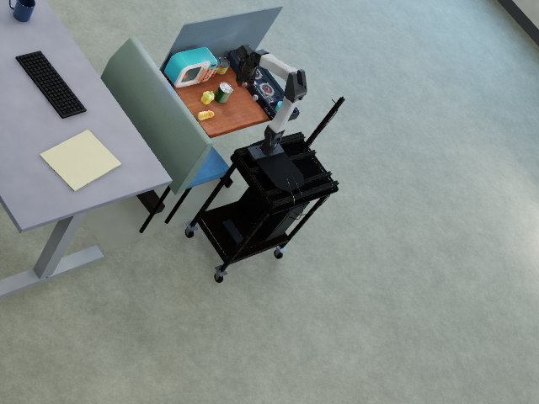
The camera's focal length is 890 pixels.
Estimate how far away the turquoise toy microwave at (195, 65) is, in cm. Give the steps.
Physical size: about 25.5 cm
Edge pixels: (165, 73), (217, 61)
Size in the image = sqrt((217 - 165)^2 + (73 - 61)^2) = 53 px
Distance from the camera = focal length * physical size / size in the image = 890 * 25.5 / 53 = 428.2 cm
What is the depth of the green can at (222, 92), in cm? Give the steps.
Physical size: about 10.1 cm
Edge pixels: (217, 101), (228, 84)
Size in the image = sqrt((228 - 217)^2 + (101 - 84)^2) = 20 px
Distance from the camera = focal length * physical size / size in the image = 890 * 10.1 / 20 = 449.4 cm
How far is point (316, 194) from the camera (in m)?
4.361
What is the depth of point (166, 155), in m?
4.178
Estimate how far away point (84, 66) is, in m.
4.013
